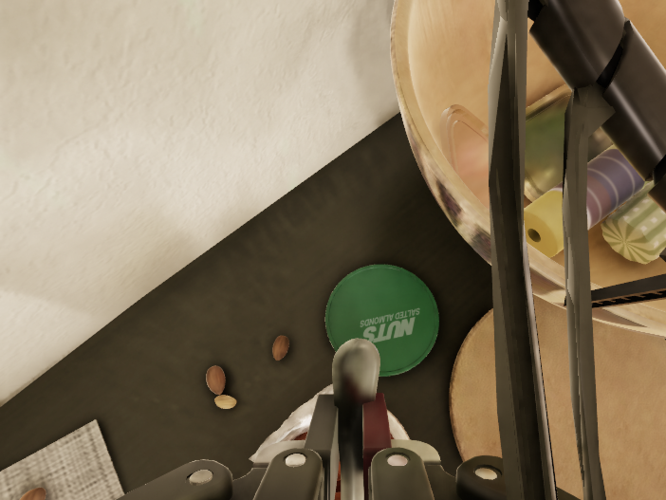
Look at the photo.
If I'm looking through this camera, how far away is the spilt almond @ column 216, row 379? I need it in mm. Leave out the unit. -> 292
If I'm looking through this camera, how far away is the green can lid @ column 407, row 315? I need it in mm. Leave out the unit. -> 313
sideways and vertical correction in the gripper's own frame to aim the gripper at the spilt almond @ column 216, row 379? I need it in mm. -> 103 to the left / 43 down
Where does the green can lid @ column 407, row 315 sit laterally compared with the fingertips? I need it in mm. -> 37 to the right
